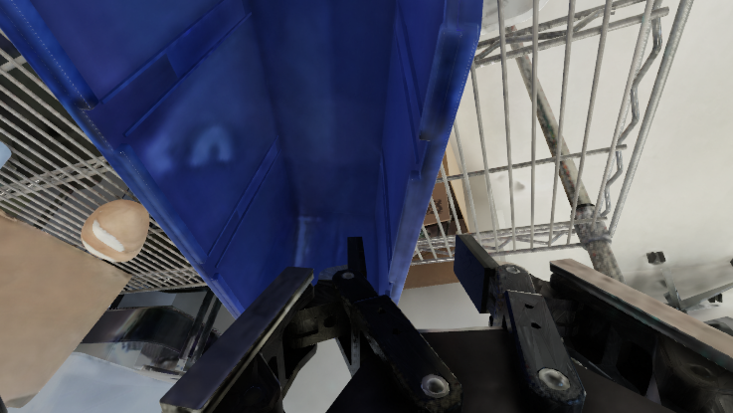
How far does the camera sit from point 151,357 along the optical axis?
908 mm

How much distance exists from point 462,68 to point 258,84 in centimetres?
18.9

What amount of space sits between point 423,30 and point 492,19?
2.005 ft

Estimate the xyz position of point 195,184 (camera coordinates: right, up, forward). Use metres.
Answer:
(-0.099, 0.013, 0.192)

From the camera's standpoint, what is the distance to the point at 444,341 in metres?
0.091

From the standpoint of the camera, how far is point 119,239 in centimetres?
38.3

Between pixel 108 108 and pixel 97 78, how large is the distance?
0.038 ft

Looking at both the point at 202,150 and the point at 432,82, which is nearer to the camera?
the point at 432,82

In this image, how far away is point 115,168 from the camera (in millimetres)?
142

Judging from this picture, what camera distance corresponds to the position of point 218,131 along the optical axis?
20.5cm

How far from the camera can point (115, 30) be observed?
12.6 cm

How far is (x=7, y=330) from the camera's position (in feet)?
1.526

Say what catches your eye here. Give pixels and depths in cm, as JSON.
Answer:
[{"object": "bread loaf", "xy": [104, 232], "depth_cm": 37.3}]

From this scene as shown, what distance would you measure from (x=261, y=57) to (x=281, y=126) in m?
0.063

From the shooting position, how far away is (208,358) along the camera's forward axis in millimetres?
77

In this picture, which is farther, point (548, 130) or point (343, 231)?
point (548, 130)

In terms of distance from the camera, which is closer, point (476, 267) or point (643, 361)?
point (643, 361)

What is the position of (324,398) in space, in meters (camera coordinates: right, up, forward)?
(-0.126, -0.584, 1.005)
